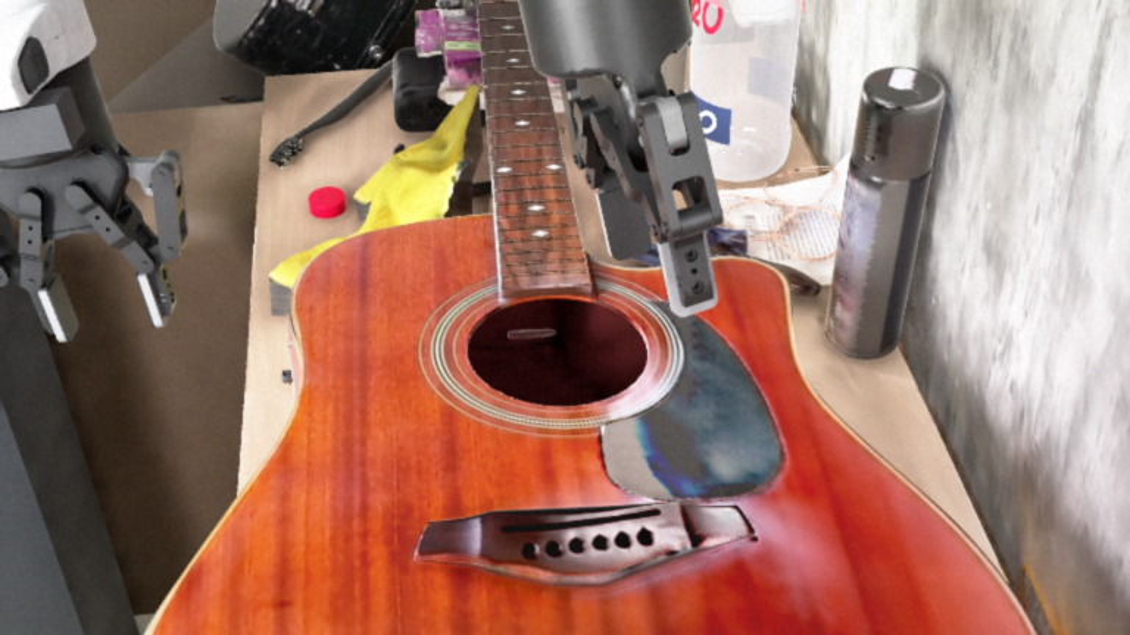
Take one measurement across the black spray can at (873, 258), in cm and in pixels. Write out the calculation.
True span ~ 5.0 cm
Edge pixels: (835, 253), (913, 264)
Span in pixels = sqrt((913 - 835)**2 + (264 - 253)**2) = 79 px
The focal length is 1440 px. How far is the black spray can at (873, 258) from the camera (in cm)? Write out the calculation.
Depth = focal length * true span / span in pixels = 1440 * 5.0 / 79 = 91.1 cm
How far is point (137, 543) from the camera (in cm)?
186.8
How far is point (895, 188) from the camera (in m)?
0.891
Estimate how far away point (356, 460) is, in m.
0.734
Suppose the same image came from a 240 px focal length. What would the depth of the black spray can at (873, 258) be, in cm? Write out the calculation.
Depth = focal length * true span / span in pixels = 240 * 5.0 / 79 = 15.2 cm
